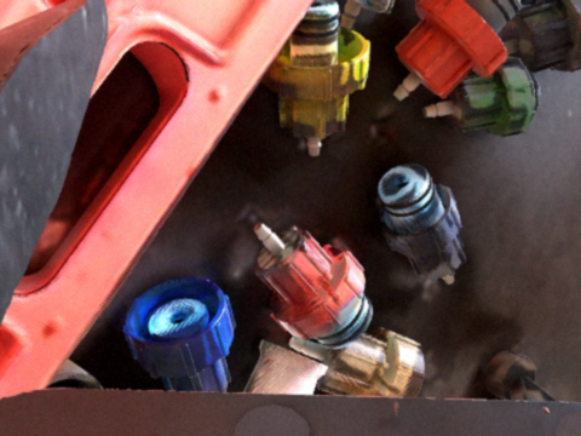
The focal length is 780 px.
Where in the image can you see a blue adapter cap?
(193, 351)

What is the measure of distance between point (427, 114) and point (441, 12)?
0.070 metres

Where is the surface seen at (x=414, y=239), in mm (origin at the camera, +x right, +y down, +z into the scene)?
(73, 12, 459)

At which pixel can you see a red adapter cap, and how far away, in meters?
(437, 41), 0.447 meters

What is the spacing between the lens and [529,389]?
55.1cm

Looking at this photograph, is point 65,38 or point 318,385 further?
point 318,385

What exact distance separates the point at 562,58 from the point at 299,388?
275 mm

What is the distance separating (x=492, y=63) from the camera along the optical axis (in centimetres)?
44.4

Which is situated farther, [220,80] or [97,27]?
[220,80]

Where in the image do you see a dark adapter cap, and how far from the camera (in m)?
(413, 221), 0.458 m

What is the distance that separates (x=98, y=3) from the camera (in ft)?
0.397

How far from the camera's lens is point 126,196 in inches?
13.65

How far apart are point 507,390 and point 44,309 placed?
346 millimetres

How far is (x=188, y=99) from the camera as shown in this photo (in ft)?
1.164

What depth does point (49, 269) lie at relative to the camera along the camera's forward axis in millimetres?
379

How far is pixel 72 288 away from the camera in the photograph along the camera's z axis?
34.1 centimetres

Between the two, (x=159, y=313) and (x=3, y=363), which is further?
(x=159, y=313)

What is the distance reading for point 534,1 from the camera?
482mm

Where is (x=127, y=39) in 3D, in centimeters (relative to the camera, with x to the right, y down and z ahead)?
(-6.9, -7.6, 33.6)

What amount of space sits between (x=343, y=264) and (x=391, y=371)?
75 mm
